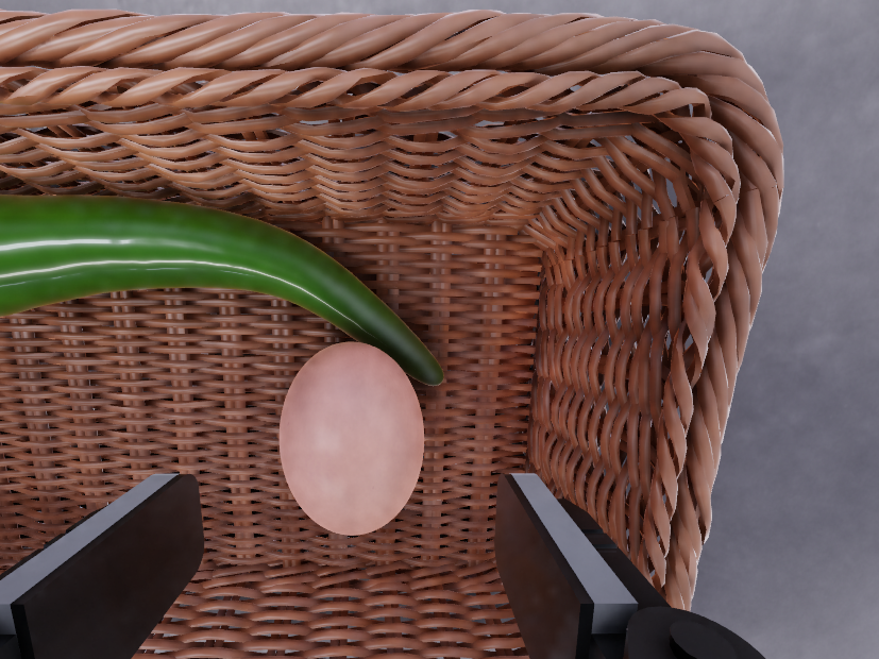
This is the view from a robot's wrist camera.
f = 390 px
1. Where does the spot at (419, 341) sit, left or right, with respect to the gripper?
Right
2. Horizontal and vertical move so the jaws point at the pinkish brown egg in centimeters?
Right 0.6 cm / up 1.1 cm
3. The spot at (290, 142): left or right of the hand?
Left
4. Required end-effector translation to the spot at (463, 273) in centimeters?
Right 3.3 cm / up 5.4 cm / forward 6.4 cm
